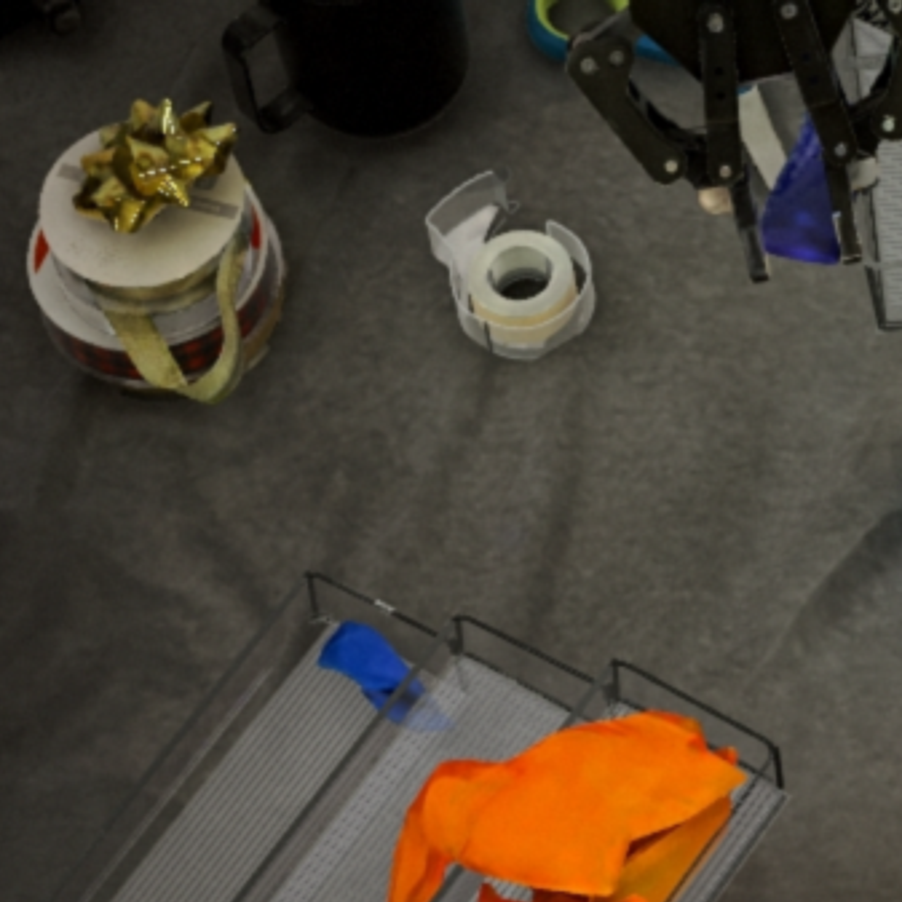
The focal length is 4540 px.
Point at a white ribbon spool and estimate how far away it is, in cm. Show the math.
Location: (103, 258)
Edge pixels: (53, 260), (240, 274)
Apparent size = √((240 - 53)² + (274 - 260)²) = 188 px
Physical size ≈ 7.8 cm
Distance = focal length × physical size / apparent size = 4540 × 7.8 / 188 = 188.4 cm
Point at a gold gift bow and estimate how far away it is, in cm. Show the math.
Location: (161, 143)
Edge pixels: (88, 216), (211, 103)
Apparent size = √((211 - 88)² + (216 - 103)²) = 167 px
Physical size ≈ 6.7 cm
Distance = focal length × physical size / apparent size = 4540 × 6.7 / 167 = 182.1 cm
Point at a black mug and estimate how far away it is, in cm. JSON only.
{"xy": [384, 46], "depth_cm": 186.0}
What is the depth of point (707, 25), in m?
1.571
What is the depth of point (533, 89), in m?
1.938
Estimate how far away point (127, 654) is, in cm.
179.9
